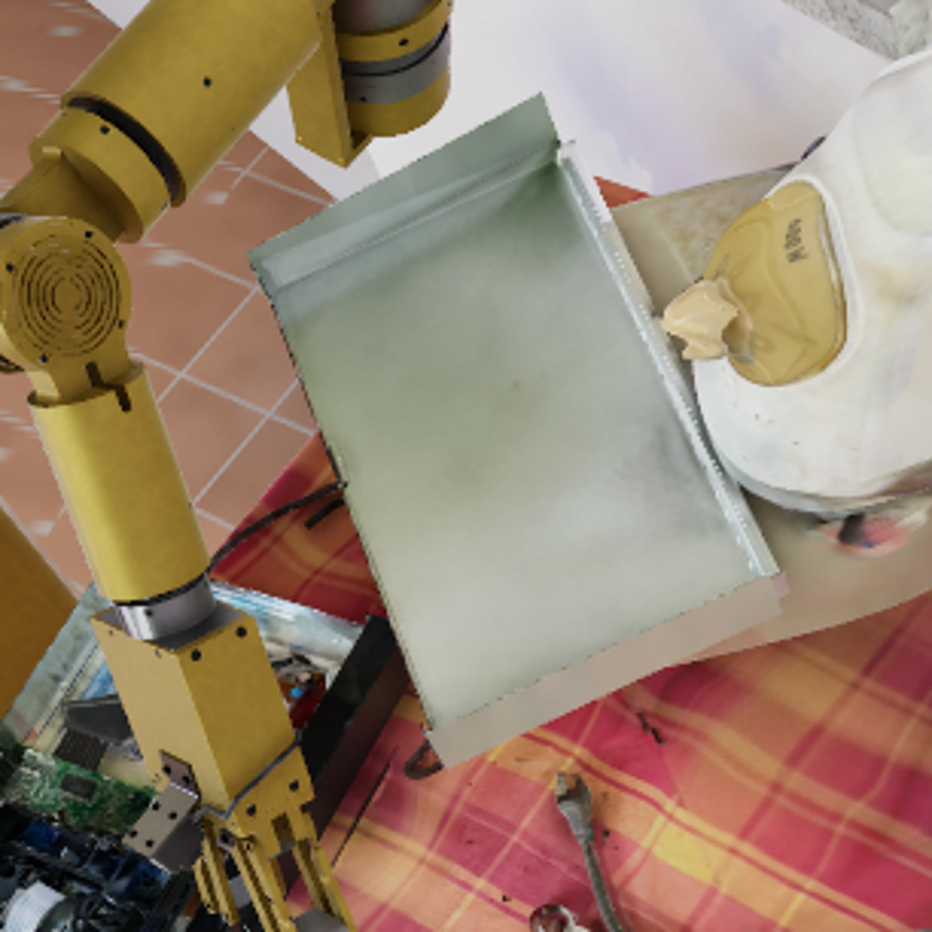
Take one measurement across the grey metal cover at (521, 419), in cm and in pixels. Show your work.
Actual size ≈ 20.0 cm
Edge pixels: (346, 505), (672, 346)
Size in pixels = √((672 - 346)² + (505 - 346)²) = 363 px
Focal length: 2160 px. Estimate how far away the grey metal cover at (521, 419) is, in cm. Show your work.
Depth = focal length · actual size / size in pixels = 2160 · 20.0 / 363 = 119.0 cm
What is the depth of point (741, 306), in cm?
105.0
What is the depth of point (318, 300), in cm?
127.1
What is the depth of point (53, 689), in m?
1.302
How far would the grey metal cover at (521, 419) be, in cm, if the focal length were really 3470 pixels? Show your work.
Depth = focal length · actual size / size in pixels = 3470 · 20.0 / 363 = 191.2 cm
